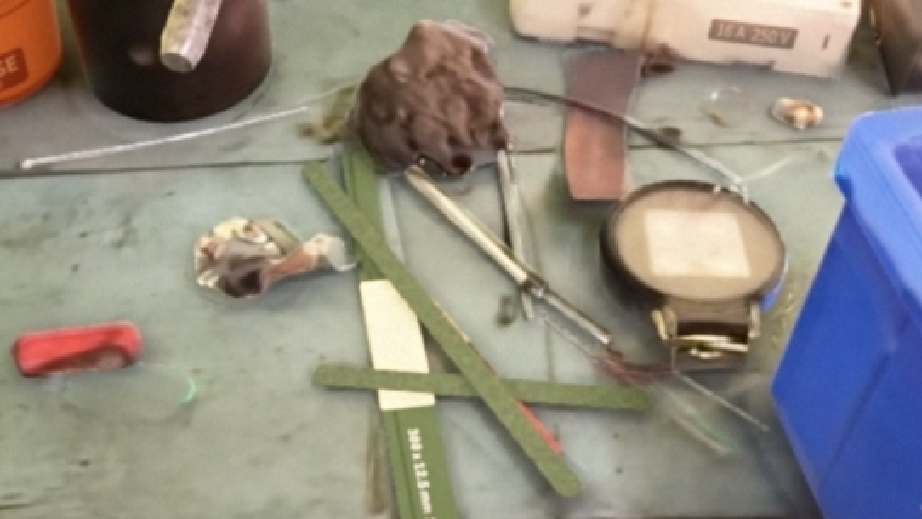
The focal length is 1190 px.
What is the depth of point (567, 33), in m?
0.76
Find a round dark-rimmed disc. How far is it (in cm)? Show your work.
Position in the image: (648, 237)
Edges: (598, 237), (768, 307)
Span in pixels = √((768 - 598)² + (307 - 237)²) = 184 px
Physical span ≈ 8.9 cm
Depth = focal length × physical span / span in pixels = 1190 × 8.9 / 184 = 57.6 cm
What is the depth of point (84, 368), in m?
0.61
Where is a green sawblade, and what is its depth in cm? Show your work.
Position in the image: (363, 375)
Edges: (314, 374), (472, 386)
Span in pixels = √((472 - 314)² + (386 - 374)²) = 158 px
Physical span ≈ 7.9 cm
Depth = focal length × physical span / span in pixels = 1190 × 7.9 / 158 = 59.5 cm
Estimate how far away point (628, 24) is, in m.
0.74
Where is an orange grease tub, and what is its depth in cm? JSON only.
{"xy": [12, 63], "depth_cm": 73.4}
